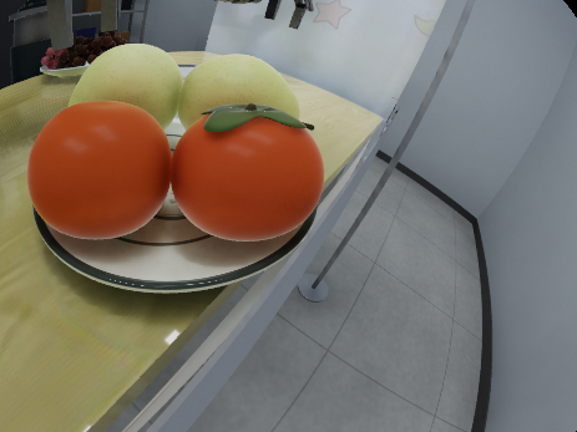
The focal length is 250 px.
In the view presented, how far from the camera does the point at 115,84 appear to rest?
99mm

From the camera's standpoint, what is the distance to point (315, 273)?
3.623ft

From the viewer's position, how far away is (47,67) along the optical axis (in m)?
0.244

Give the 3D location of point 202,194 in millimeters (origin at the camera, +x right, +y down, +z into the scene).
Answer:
(-31, -8, 86)

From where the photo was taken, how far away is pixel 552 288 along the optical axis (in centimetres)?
71.4

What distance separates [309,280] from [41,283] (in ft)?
3.373

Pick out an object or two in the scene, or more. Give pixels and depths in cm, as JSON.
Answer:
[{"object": "orange persimmon", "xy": [248, 183], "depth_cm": 8.5}]

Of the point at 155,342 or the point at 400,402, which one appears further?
the point at 400,402

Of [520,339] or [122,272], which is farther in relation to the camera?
[520,339]

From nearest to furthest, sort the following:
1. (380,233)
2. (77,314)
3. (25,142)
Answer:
(77,314), (25,142), (380,233)

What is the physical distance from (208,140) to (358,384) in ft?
3.197

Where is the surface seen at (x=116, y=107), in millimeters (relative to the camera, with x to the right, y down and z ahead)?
(-69, -45, 78)

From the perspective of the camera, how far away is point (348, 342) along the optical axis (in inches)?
34.62

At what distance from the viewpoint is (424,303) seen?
1158 millimetres

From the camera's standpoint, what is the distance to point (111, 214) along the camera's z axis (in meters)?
0.075

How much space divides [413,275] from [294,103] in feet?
4.622

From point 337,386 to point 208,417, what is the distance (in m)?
0.451

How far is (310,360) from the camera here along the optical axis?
2.581 ft
